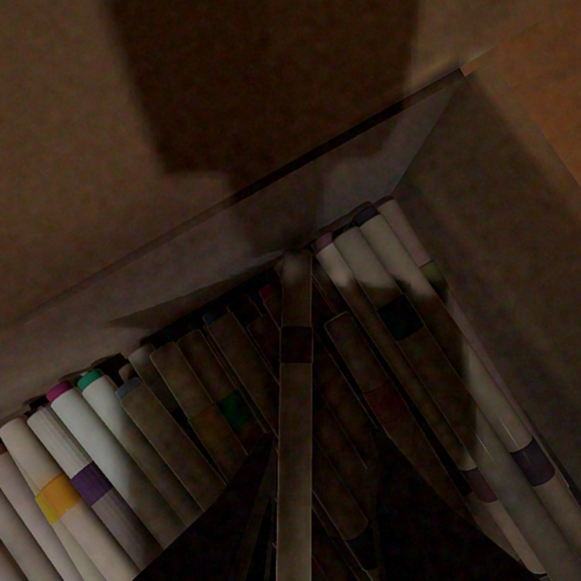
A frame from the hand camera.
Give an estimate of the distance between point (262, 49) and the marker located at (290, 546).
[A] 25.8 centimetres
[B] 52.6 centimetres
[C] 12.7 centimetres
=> [C] 12.7 centimetres
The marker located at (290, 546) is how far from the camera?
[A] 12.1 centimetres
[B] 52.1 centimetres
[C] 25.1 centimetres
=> [A] 12.1 centimetres
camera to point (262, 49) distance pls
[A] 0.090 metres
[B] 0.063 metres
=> [B] 0.063 metres
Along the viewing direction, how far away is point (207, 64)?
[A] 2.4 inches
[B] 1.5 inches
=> [A] 2.4 inches
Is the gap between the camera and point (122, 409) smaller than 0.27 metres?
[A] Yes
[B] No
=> [A] Yes
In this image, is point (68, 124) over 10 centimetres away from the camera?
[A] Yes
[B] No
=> [B] No
